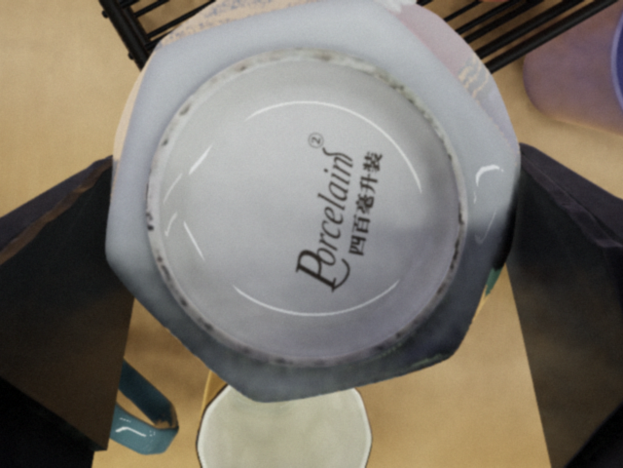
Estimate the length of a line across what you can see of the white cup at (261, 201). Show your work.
Actual size ≈ 6.1 cm
Opposite edges: (110, 201), (517, 201)
Size in pixels = 517 - 110 = 407 px
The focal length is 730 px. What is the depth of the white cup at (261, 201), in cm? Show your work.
Depth = focal length × actual size / size in pixels = 730 × 6.1 / 407 = 10.9 cm
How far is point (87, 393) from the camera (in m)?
0.118
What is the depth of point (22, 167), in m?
0.412
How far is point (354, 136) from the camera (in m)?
0.107
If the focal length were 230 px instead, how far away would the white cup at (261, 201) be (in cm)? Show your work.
Depth = focal length × actual size / size in pixels = 230 × 6.1 / 407 = 3.4 cm
